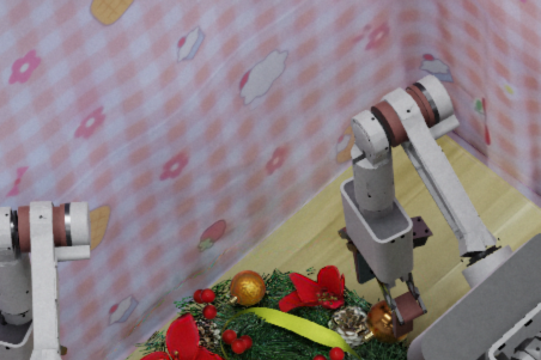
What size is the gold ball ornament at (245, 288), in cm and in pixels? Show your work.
Physical size ≈ 3.8 cm
Endpoints: (229, 288), (265, 288)
Size in the image = 265 − 229 = 36 px
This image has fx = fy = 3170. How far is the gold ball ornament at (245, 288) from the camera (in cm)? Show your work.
Depth = focal length × physical size ÷ size in the image = 3170 × 3.8 ÷ 36 = 334.6 cm
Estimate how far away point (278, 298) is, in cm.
343.3
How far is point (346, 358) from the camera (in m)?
3.389
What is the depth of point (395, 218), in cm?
318.0
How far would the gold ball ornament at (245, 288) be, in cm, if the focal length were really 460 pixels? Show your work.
Depth = focal length × physical size ÷ size in the image = 460 × 3.8 ÷ 36 = 48.6 cm
